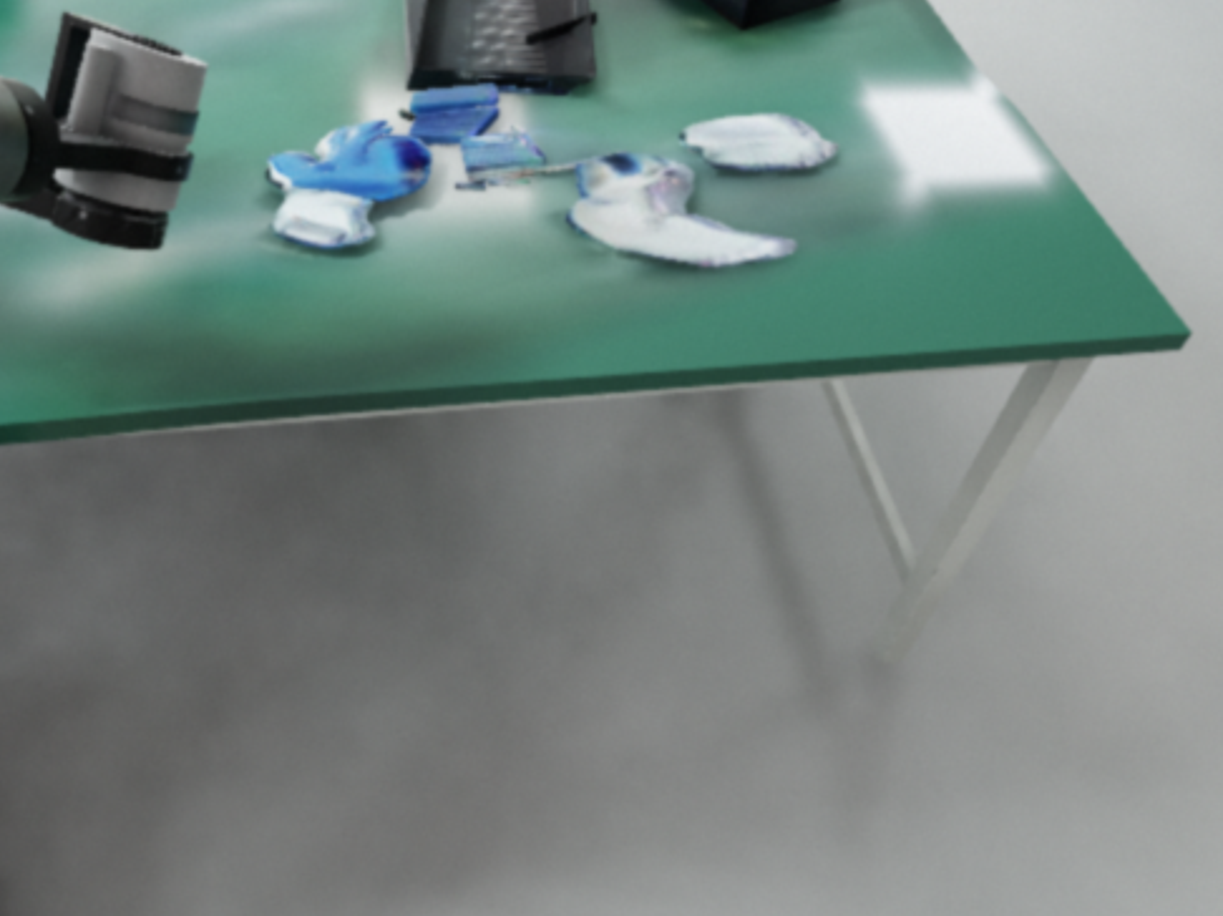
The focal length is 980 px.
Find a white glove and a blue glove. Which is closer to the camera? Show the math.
White glove: pixel (776, 139), depth ≈ 113.2 cm
Blue glove: pixel (398, 167), depth ≈ 101.5 cm
Comparison: 101.5 < 113.2
Answer: blue glove
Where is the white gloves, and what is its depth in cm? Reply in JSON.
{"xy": [650, 210], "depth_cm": 100.7}
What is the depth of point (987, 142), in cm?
120.4
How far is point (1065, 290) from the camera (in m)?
1.02
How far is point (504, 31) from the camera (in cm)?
125.8
